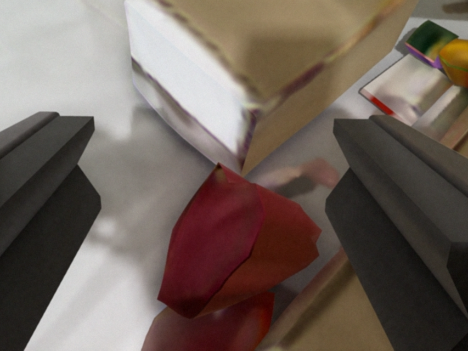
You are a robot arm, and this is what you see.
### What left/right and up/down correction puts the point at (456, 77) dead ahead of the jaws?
right 0.10 m / up 0.00 m

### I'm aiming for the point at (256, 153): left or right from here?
right

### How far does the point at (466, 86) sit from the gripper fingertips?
0.14 m

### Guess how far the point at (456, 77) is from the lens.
0.19 m

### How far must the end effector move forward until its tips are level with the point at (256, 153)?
0.04 m

